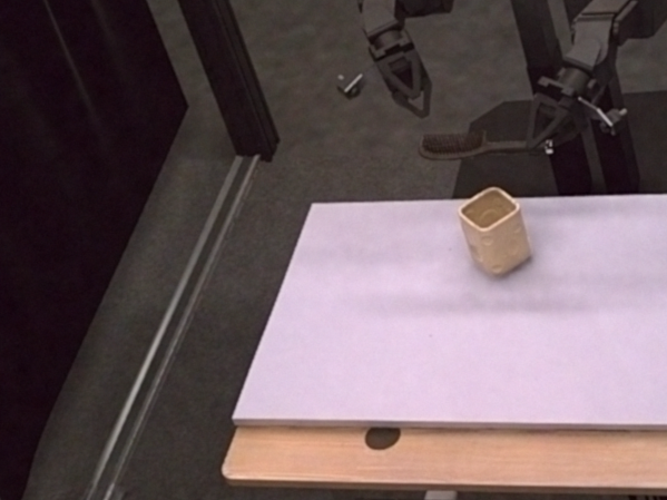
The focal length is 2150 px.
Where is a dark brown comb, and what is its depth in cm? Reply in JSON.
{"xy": [466, 153], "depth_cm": 331.1}
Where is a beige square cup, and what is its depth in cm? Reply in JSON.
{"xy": [490, 221], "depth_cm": 348.6}
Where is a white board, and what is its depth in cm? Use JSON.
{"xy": [606, 303], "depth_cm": 335.8}
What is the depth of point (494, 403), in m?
3.25
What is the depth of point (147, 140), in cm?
473.0
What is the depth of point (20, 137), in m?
4.19
